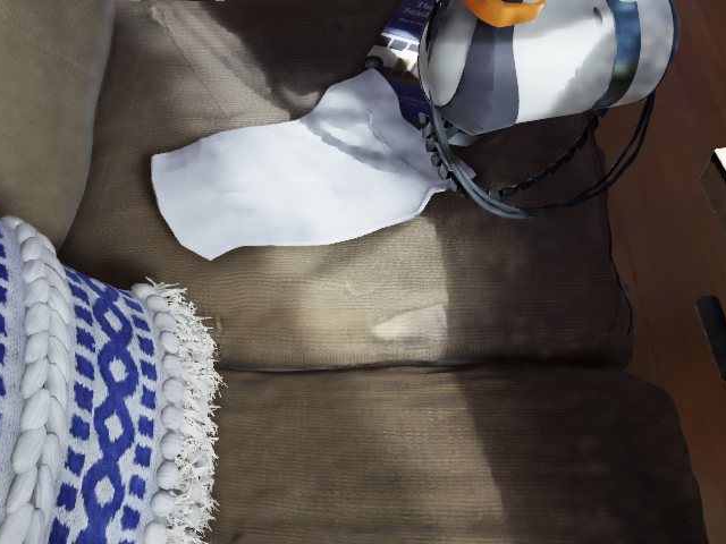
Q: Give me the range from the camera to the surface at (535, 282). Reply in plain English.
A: About 67.9 centimeters.
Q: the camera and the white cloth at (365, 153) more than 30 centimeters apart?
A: yes
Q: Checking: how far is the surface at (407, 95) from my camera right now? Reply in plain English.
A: 82.9 centimeters from the camera.
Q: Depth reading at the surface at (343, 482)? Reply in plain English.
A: Maybe 58.6 centimeters.
